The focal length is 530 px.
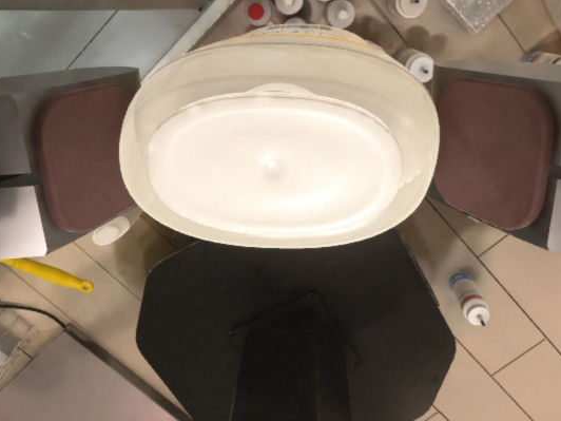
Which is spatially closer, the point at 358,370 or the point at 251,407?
the point at 251,407

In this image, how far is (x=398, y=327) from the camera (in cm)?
95.0

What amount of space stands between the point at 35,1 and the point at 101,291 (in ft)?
3.258

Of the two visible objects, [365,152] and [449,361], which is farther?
[449,361]

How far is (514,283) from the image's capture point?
119.4cm

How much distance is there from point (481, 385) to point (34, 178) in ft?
4.519

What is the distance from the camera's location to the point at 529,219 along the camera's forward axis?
10.5 cm

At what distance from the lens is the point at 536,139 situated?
100mm

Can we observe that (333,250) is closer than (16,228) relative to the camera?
No

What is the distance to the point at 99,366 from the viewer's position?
1284 millimetres

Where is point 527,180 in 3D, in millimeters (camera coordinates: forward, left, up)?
(103, -49, 6)

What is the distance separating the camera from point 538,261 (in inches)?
46.11

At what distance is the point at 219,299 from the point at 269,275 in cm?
10.0

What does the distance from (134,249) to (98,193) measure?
3.707 ft

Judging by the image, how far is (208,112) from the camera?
0.092 metres

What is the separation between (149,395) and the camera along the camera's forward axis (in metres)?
1.315

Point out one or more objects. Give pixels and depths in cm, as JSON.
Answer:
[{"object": "yellow label bottle", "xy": [276, 115], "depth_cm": 9.2}, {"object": "white bottle", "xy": [345, 11], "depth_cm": 83.9}]

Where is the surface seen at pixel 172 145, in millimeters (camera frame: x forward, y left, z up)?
(94, 19, 11)
